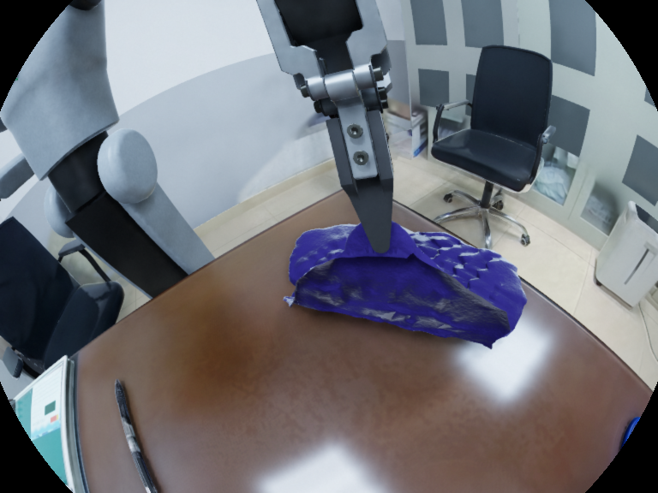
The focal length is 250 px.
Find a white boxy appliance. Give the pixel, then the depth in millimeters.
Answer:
(602,269), 724 millimeters

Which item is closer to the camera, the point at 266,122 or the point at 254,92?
the point at 254,92

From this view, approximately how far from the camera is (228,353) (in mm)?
203

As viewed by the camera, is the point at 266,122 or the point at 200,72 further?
the point at 266,122

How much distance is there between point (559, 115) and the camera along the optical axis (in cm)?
82.0

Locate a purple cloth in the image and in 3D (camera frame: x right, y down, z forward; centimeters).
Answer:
[480, 285], at (14.4, 3.7, 20.1)

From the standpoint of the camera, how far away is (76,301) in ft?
2.15

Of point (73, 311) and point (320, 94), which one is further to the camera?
point (73, 311)

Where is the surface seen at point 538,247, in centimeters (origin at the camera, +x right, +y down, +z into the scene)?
(123.2, 0.8, 107.2)

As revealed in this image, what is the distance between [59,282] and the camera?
0.64m

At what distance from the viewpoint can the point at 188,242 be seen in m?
0.52

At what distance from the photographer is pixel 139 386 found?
0.586 ft

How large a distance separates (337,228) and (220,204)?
1.64 metres

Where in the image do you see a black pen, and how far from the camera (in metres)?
[121,395], 0.160 metres

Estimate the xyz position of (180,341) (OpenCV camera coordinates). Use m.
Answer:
(-0.162, 0.103, 0.219)

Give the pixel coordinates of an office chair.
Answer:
[522,119]

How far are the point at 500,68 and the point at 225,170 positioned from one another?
1855 millimetres

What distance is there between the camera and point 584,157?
0.79 m

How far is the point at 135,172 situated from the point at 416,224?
44.6 centimetres

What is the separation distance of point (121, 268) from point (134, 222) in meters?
0.16

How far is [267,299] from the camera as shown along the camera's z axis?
245mm
